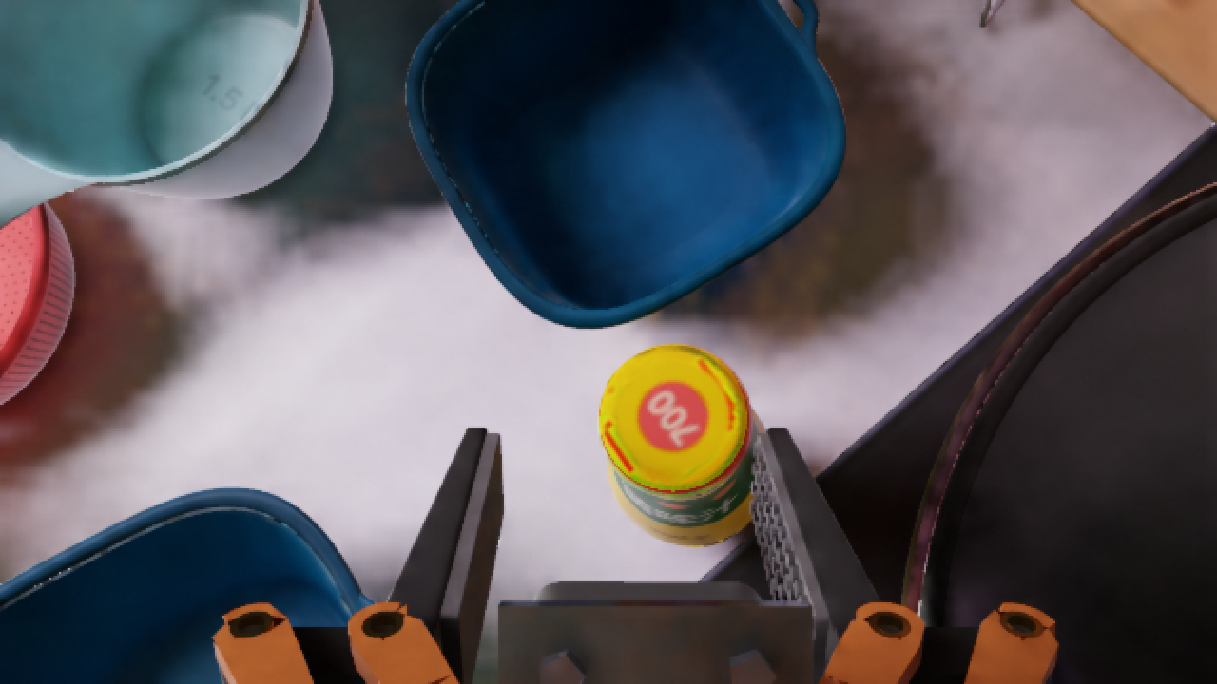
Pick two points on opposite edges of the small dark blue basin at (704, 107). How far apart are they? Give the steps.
Actual size ≈ 18.6 cm
Edge pixels: (425, 164), (842, 164)
Size in the image = 842 − 425 = 417 px
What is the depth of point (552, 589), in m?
0.095
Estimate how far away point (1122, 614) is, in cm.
26.6
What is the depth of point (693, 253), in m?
0.491
